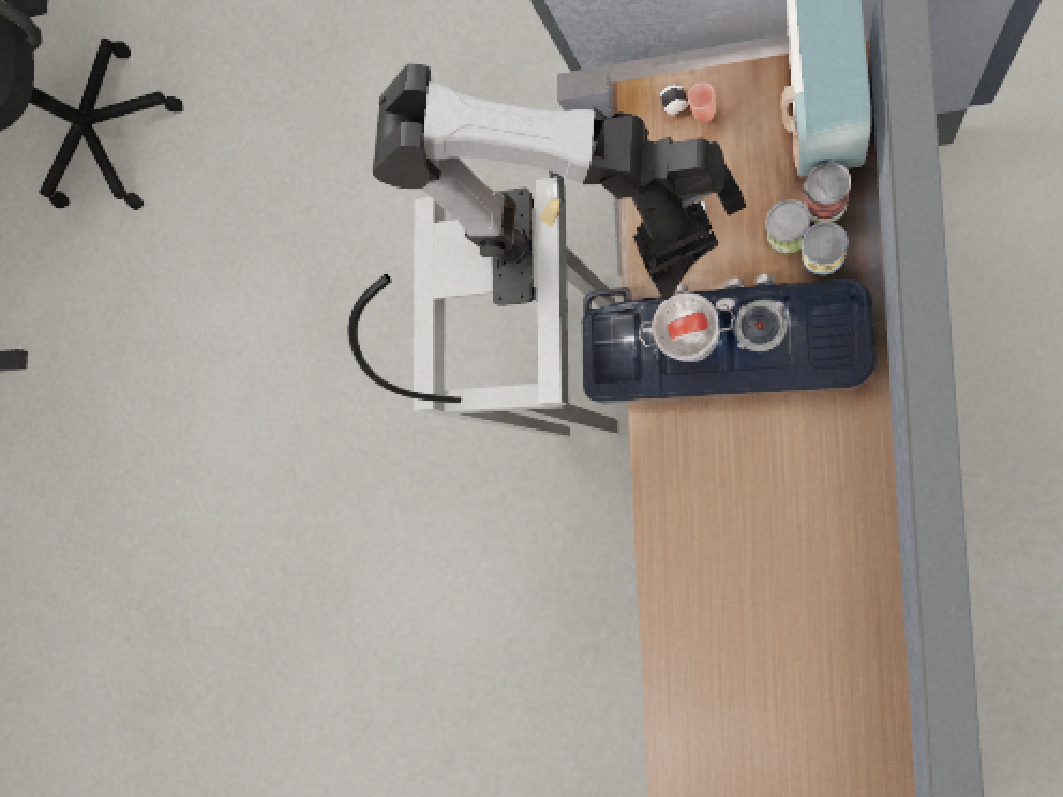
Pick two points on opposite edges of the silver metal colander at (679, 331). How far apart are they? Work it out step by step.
True size ≈ 9.8 cm
Opposite edges: (663, 351), (707, 299)
Size in pixels = sqrt((707 - 663)^2 + (351 - 299)^2) = 68 px
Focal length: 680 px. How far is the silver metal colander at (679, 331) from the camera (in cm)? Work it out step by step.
Depth = focal length * true size / size in pixels = 680 * 9.8 / 68 = 98.0 cm
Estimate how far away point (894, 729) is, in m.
0.952
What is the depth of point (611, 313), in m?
1.103
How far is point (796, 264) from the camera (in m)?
1.044
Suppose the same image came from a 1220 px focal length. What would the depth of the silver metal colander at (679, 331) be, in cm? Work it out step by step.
Depth = focal length * true size / size in pixels = 1220 * 9.8 / 68 = 175.8 cm
